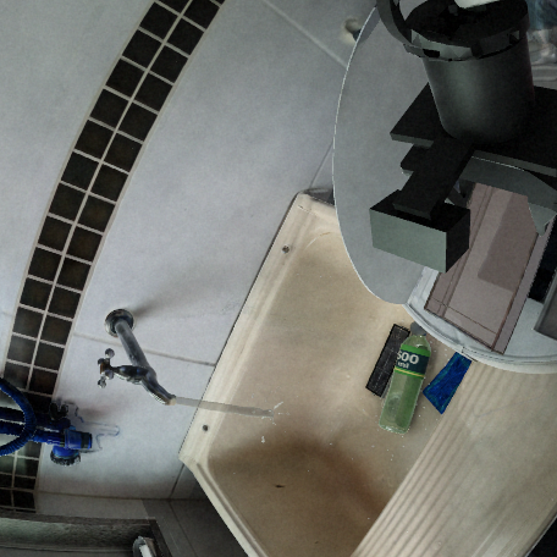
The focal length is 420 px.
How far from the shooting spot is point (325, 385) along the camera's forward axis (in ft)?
2.78

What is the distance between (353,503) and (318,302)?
42.6cm

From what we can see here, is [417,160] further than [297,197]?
No

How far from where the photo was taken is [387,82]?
273mm

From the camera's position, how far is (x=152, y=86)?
21.38 inches

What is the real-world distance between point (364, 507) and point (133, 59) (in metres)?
0.89

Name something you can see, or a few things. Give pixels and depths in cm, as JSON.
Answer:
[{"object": "chrome wall tap", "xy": [142, 376], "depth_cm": 49.5}, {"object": "blue hose", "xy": [70, 441], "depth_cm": 59.2}, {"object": "green bottle", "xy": [404, 378], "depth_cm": 72.8}]

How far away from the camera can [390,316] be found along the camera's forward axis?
846 mm

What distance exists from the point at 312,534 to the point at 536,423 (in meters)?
0.47

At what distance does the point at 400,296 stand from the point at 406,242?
216 mm

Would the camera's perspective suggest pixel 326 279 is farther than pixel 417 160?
Yes

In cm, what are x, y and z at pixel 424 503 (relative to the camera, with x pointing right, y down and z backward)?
(19.2, 31.0, -49.4)

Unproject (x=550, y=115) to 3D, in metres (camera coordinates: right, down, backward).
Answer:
(0.145, -0.091, -0.183)

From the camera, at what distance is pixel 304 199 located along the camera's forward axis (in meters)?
0.73

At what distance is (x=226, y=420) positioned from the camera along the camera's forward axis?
0.76 metres

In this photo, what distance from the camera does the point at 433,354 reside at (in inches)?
29.87

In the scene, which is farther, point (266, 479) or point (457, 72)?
point (266, 479)

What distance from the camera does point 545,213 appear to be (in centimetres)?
20.3
